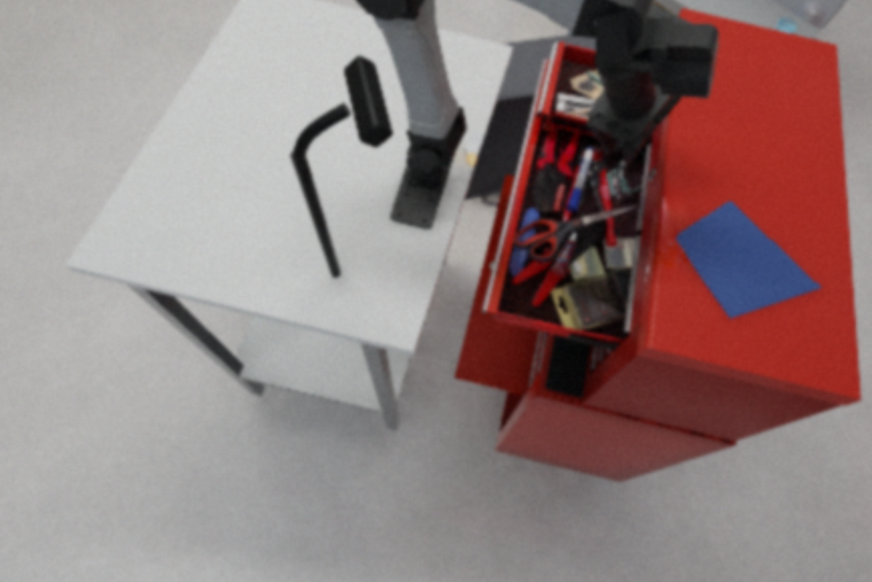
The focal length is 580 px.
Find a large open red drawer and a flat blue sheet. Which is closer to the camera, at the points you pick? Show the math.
Large open red drawer: at (508, 293), depth ~ 88.0 cm
Flat blue sheet: at (736, 266), depth ~ 74.8 cm
Comparison: 74.8 < 88.0
Closer: flat blue sheet
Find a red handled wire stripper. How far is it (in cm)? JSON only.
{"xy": [595, 174], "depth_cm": 97.0}
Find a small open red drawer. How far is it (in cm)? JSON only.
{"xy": [568, 67], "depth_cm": 103.0}
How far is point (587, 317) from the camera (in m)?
0.855
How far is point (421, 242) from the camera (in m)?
0.907
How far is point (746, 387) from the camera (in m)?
0.739
